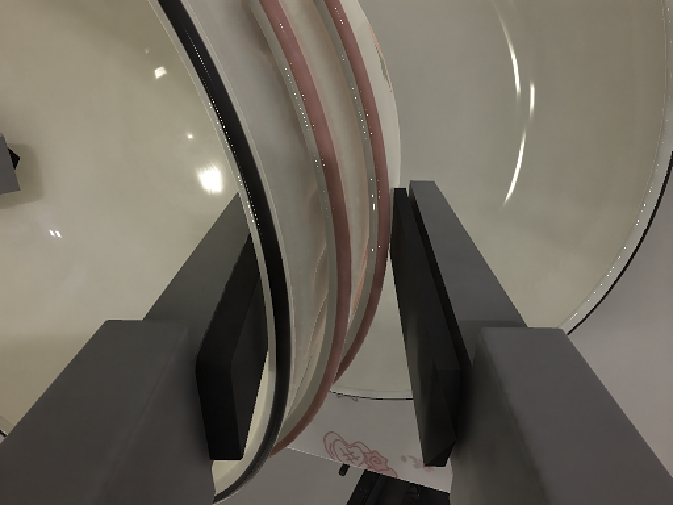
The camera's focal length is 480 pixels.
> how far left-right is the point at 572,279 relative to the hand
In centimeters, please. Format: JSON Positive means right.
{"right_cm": 6.4}
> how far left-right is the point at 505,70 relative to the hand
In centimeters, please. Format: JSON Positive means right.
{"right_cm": 4.5}
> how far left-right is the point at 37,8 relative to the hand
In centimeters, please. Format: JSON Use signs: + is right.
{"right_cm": -6.8}
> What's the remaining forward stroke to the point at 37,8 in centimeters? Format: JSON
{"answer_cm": 4.1}
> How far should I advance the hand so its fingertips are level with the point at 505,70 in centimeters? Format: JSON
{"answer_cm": 6.9}
